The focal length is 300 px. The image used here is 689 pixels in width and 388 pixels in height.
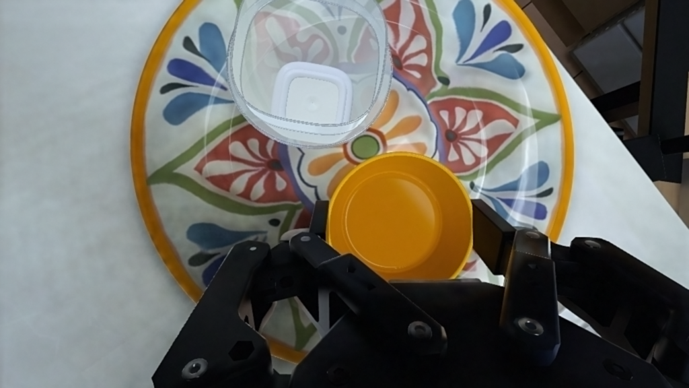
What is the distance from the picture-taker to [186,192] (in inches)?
6.59

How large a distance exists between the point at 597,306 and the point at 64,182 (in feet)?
0.88

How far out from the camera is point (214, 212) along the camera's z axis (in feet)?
0.56

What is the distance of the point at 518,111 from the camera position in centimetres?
19.1

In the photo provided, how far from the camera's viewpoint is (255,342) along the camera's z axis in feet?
0.23

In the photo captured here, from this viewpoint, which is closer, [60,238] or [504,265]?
[504,265]

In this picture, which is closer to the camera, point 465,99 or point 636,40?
point 465,99

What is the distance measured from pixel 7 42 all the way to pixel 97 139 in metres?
0.08

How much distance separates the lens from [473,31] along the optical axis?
191mm

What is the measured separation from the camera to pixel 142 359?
0.572 feet

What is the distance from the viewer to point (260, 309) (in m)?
0.11

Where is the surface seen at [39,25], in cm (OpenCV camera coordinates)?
(-18.1, -10.0, 17.8)

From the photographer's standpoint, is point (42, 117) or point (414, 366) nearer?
point (414, 366)

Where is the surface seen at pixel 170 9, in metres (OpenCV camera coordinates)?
(-0.107, -0.114, 0.186)

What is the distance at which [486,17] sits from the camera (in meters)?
0.19

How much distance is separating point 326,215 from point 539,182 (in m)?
0.14

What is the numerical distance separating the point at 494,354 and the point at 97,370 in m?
0.21
